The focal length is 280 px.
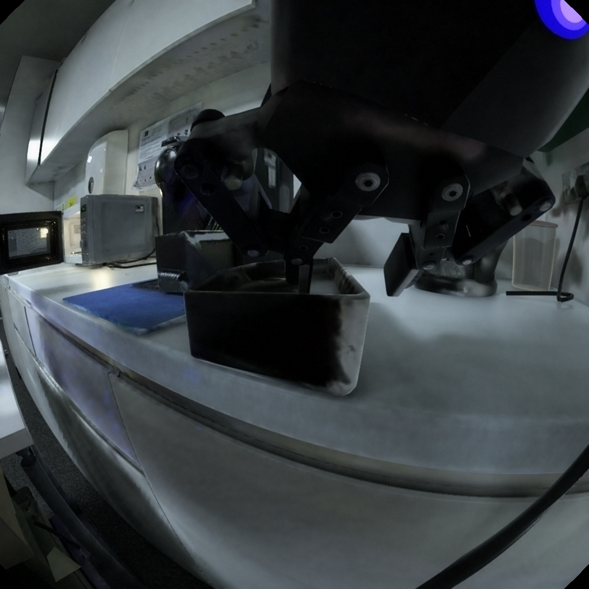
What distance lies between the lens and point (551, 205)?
2.66 inches

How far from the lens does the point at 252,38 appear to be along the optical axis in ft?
1.723

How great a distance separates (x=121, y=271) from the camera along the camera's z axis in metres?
0.640

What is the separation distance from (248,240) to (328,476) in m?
0.146

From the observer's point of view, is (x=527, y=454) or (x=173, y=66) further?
(x=173, y=66)

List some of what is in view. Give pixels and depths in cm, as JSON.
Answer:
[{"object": "cabinet door", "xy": [88, 69], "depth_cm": 67.7}, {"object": "silver microwave", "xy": [99, 236], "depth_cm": 75.3}, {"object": "drawer", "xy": [54, 350], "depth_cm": 37.7}]

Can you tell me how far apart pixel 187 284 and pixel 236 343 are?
20.2cm

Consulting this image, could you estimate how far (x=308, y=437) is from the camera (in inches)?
5.47

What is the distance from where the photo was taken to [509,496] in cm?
10.5

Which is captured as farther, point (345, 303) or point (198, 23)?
point (198, 23)

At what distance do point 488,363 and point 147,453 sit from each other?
1.157 ft

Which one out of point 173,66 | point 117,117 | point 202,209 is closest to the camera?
point 202,209

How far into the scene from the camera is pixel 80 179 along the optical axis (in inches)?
50.52

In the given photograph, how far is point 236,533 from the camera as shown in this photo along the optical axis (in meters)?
0.218

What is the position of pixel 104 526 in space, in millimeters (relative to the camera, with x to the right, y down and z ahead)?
(-711, 871, 588)

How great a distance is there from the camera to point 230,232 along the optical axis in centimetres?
10.0

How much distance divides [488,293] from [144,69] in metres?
1.085

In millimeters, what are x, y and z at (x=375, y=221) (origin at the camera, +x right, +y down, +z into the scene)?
(200, -180, 640)
